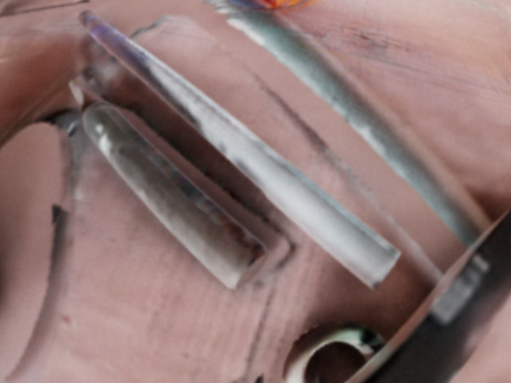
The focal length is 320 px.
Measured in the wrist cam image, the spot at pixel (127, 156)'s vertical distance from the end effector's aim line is 6.0 centimeters up.
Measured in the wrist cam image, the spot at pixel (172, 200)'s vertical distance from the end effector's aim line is 4.6 centimeters up.
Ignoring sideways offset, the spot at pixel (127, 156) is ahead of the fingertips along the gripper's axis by 4.9 centimeters.
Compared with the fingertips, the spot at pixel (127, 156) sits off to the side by 6.7 centimeters left.
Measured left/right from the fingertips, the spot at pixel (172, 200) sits 4.2 centimeters left.
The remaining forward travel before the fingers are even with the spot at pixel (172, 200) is 3.5 centimeters.
